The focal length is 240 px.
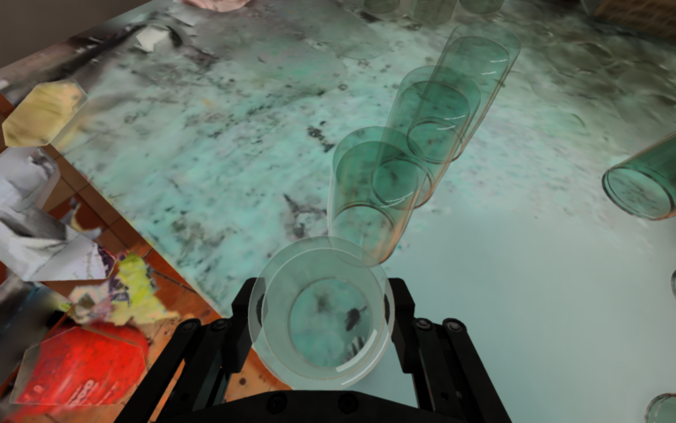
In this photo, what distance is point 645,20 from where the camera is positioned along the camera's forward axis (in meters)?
0.370

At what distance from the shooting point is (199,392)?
61 millimetres

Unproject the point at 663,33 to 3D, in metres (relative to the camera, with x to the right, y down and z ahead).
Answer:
(0.494, -0.270, 0.367)

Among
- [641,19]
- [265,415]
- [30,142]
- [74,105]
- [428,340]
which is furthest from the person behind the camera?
[641,19]

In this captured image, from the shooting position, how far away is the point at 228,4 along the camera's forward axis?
402 millimetres

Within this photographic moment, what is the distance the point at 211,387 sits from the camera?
68 millimetres

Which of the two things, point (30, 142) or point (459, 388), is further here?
point (30, 142)

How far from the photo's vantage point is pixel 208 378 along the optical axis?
66 millimetres

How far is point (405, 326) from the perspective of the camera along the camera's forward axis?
85 mm

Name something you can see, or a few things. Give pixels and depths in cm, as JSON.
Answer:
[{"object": "yellow sponge", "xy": [37, 119], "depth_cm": 26.5}, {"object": "glass", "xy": [301, 336], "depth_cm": 7.9}]

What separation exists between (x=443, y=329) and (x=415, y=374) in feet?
0.059

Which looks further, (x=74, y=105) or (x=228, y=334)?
(x=74, y=105)

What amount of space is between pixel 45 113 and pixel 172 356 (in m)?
0.372

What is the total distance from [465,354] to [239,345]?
0.232 feet

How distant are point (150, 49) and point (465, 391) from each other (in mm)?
515

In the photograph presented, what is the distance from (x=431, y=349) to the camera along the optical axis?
73 millimetres

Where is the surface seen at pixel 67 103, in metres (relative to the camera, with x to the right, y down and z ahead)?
(-0.309, -0.123, 0.276)

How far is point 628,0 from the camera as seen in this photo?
367 millimetres
